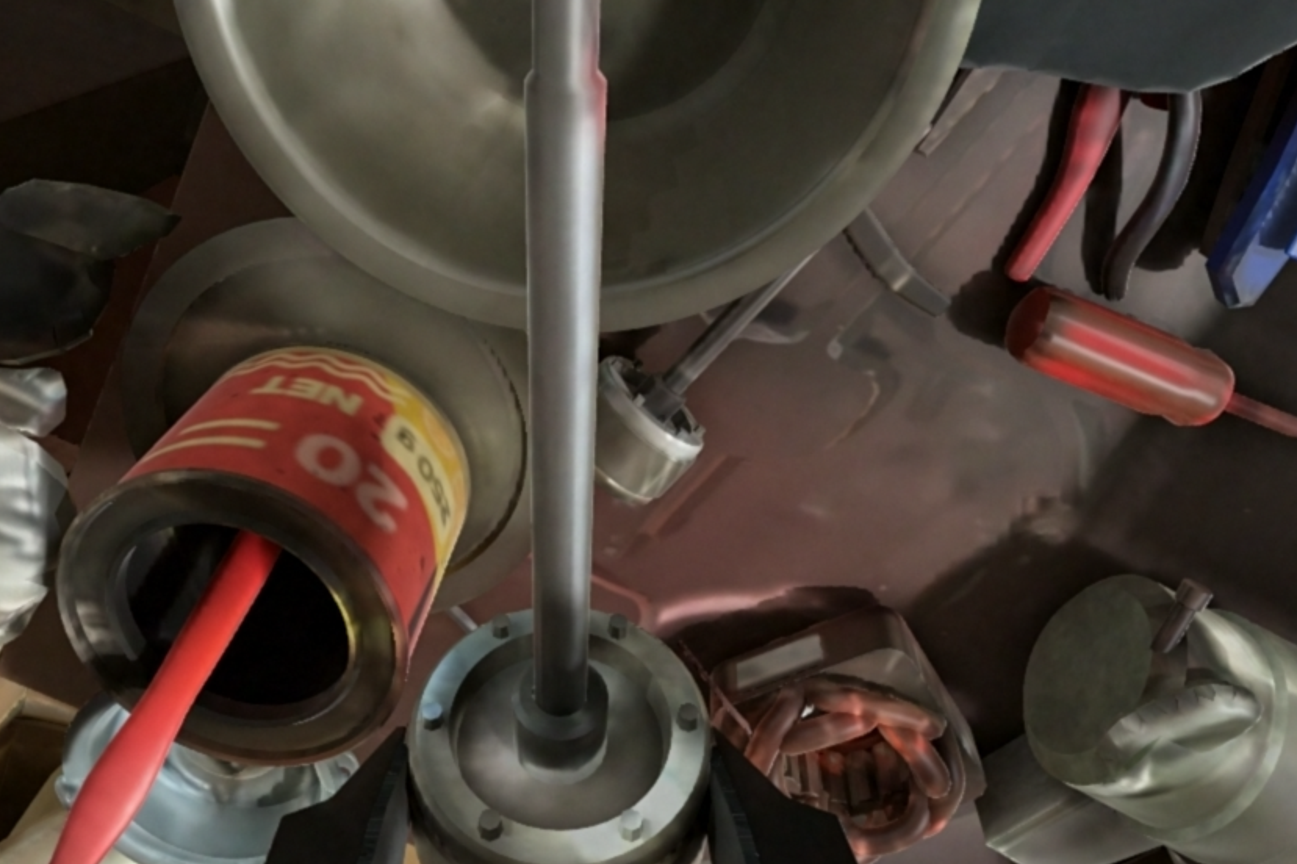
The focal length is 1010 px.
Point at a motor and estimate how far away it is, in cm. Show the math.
Location: (1272, 759)
Opposite edges: (1150, 837), (1279, 637)
Size in pixels = √((1279 - 1150)² + (837 - 637)²) = 238 px
True size ≈ 7.3 cm
Distance from the camera = focal length × true size / size in pixels = 1010 × 7.3 / 238 = 31.0 cm
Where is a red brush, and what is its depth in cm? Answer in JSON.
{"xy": [221, 608], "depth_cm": 25.9}
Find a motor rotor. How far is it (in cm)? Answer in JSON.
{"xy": [526, 725], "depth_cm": 14.2}
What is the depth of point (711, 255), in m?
0.247
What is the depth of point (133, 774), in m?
0.219
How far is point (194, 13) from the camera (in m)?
0.239
